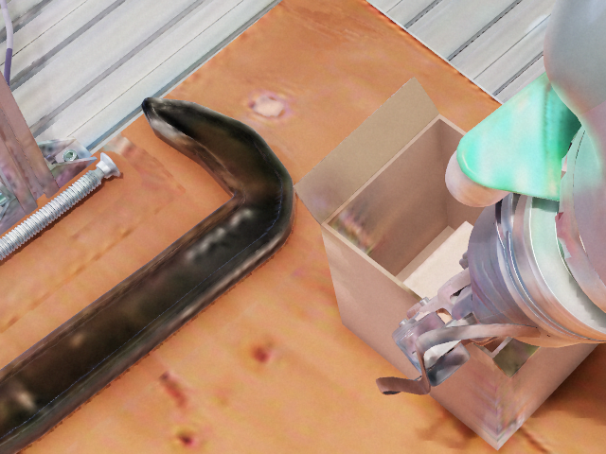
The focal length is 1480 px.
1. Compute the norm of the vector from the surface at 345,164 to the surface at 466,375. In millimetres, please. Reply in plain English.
Straight-line distance, the surface at 345,164 to the surface at 466,375: 139 mm.
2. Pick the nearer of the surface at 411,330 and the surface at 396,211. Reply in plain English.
Comparing how far the surface at 411,330 and the surface at 396,211 are from the camera, the nearer is the surface at 411,330.
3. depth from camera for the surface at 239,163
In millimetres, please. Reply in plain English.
The surface at 239,163 appears at a camera distance of 1001 mm.
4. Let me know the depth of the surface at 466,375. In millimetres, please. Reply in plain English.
The estimated depth of the surface at 466,375 from the camera is 834 mm.
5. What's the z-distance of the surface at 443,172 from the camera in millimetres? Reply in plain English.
The camera is separated from the surface at 443,172 by 916 mm.
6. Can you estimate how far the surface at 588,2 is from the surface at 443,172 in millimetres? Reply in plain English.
distance from the surface at 443,172 to the surface at 588,2 is roughly 509 mm
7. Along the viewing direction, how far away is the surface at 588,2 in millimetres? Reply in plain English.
The surface at 588,2 appears at a camera distance of 408 mm.
